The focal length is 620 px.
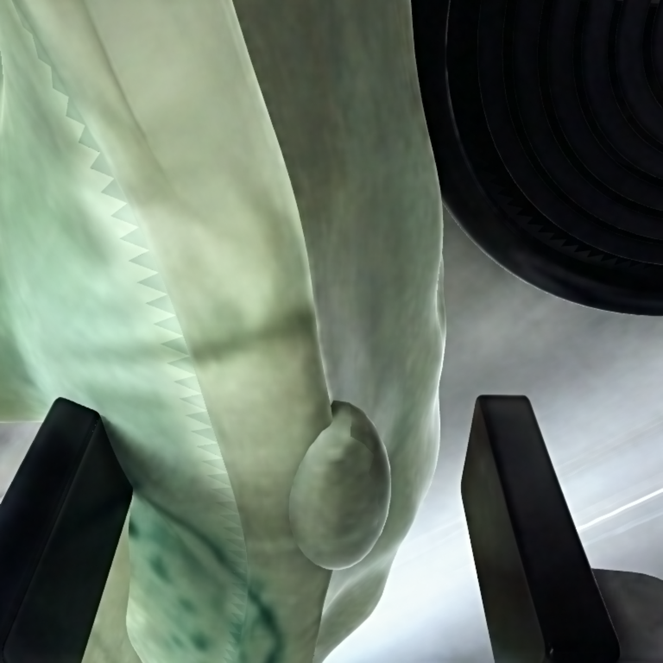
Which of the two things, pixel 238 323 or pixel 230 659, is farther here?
pixel 230 659

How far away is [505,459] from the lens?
0.254 ft

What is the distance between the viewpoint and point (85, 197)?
0.204 ft

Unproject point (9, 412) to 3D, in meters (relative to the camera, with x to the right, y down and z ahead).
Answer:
(-0.051, 0.013, 0.100)

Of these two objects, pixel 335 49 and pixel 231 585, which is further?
pixel 231 585

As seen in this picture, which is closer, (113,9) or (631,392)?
(113,9)

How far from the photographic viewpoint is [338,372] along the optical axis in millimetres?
82

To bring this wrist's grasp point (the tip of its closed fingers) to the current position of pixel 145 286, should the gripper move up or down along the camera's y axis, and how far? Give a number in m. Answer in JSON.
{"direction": "up", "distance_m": 0.019}

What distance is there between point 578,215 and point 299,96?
0.222 meters

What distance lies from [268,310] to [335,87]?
2.8 cm

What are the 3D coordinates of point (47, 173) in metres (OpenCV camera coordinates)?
(-0.029, -0.016, 0.064)

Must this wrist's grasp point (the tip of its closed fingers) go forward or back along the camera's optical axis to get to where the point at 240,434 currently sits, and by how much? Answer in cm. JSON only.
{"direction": "back", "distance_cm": 1.9}

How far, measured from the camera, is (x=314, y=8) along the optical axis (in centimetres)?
6.9

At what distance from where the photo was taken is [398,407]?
0.375ft

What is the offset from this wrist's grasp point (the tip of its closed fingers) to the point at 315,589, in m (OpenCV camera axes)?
(0.003, 0.027, 0.005)

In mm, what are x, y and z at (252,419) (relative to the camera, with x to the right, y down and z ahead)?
(-9, 11, 75)

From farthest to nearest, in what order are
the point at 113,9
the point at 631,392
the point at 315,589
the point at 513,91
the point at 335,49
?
1. the point at 631,392
2. the point at 513,91
3. the point at 315,589
4. the point at 335,49
5. the point at 113,9

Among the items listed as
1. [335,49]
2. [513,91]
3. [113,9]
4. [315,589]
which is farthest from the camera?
[513,91]

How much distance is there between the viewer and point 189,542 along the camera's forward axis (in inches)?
3.90

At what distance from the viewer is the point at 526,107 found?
0.234 m

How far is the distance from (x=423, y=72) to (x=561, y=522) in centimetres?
20.3

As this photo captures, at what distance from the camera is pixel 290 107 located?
0.062 metres

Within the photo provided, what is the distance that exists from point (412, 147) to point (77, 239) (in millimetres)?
49

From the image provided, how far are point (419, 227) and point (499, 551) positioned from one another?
49 millimetres

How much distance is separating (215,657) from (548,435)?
0.269 metres

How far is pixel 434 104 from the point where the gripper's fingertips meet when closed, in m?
0.183

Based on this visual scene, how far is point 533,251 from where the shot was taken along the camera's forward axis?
273mm
